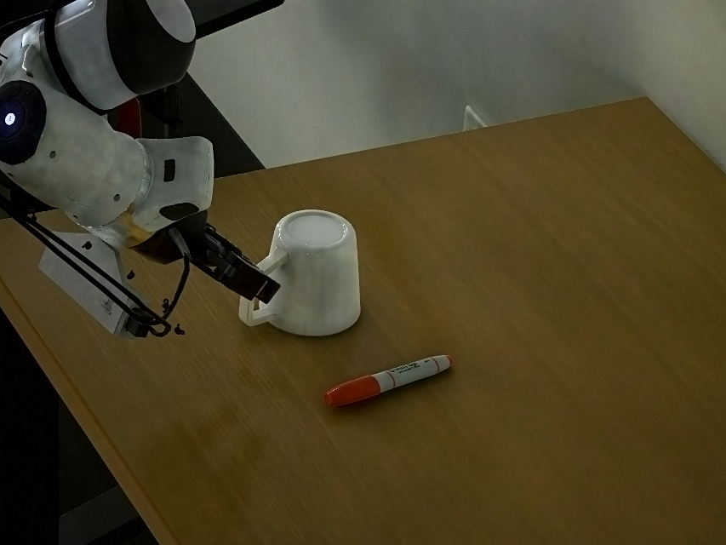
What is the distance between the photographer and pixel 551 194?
339.5 cm

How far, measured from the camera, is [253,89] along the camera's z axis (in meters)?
4.58

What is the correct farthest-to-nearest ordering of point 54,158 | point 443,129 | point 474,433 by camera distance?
point 443,129, point 474,433, point 54,158

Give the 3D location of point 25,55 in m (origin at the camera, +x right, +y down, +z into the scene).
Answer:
(-0.286, -0.184, 2.876)

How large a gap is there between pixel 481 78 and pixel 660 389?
0.89 meters

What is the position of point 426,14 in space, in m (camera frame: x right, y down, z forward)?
(0.076, -0.307, 4.043)

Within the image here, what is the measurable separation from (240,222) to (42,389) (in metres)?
0.53

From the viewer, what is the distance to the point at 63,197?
9.372 feet

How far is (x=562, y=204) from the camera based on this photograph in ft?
11.09

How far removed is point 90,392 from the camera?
305.8 centimetres

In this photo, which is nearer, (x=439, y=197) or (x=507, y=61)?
(x=439, y=197)

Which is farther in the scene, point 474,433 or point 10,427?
point 10,427

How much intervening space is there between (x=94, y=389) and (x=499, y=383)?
371 mm

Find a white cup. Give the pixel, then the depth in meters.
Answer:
(323, 272), 3.126 meters

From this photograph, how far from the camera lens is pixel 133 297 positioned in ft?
9.19

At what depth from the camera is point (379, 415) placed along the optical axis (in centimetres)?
306.0

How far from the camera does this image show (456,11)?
13.019 feet
